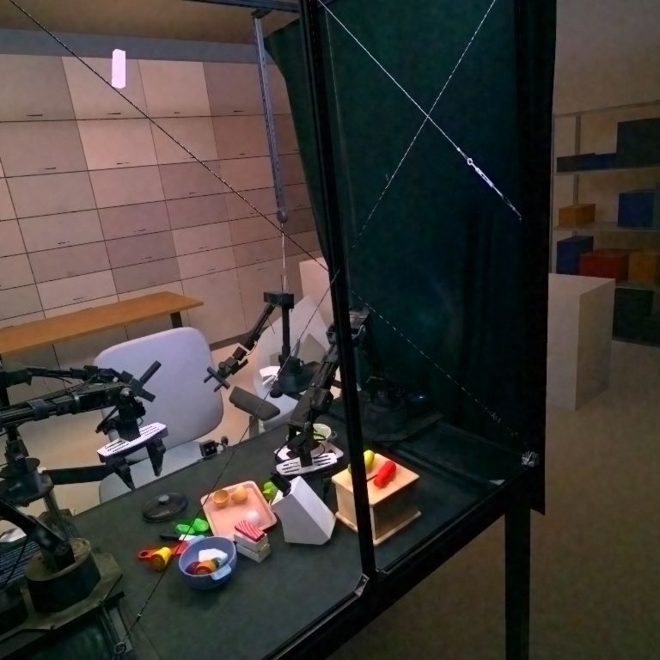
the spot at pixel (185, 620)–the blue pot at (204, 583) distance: 0.07 m
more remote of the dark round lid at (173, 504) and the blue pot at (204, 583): the dark round lid
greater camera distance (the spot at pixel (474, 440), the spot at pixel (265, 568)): the spot at pixel (474, 440)
